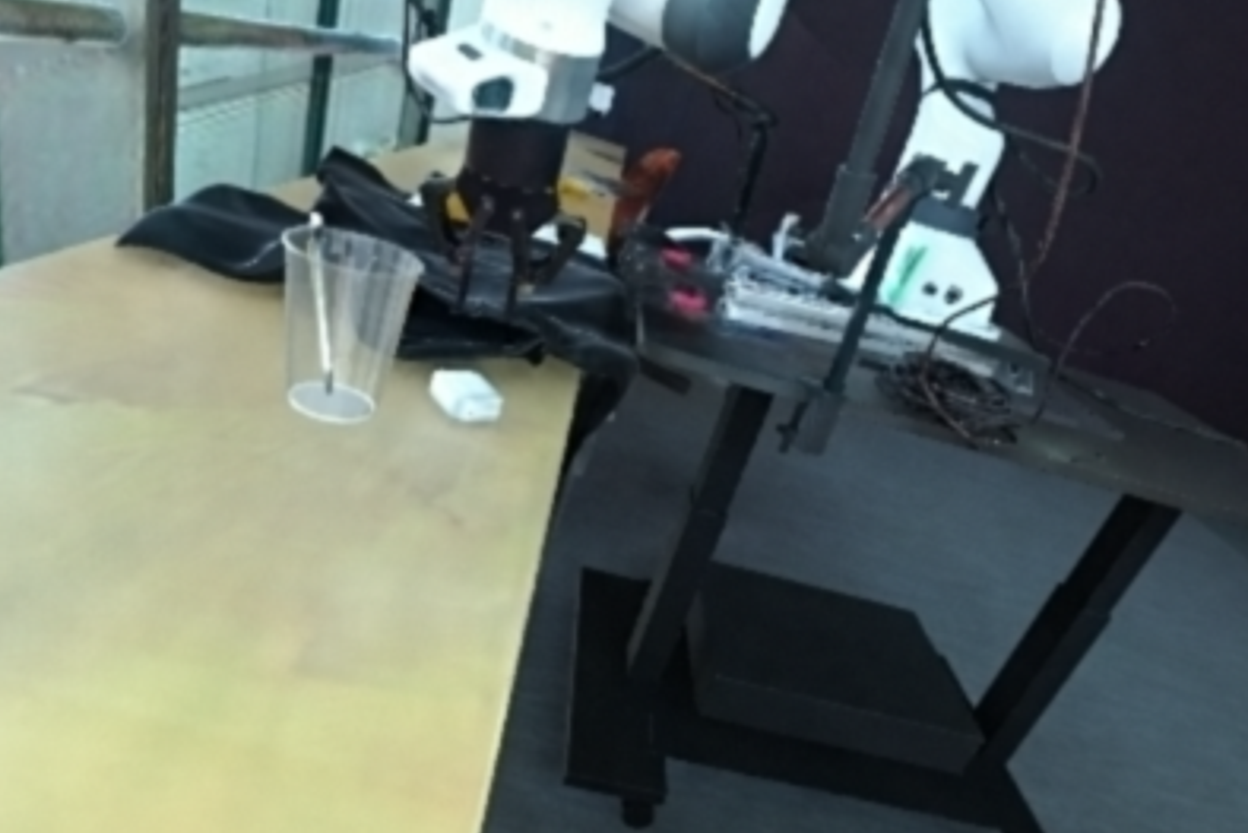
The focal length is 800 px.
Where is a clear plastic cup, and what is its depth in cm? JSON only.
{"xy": [362, 286], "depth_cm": 50.2}
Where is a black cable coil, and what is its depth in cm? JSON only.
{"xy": [980, 403], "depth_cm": 83.0}
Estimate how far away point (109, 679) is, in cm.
31.9
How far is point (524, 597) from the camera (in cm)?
44.9
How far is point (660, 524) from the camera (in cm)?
208.5
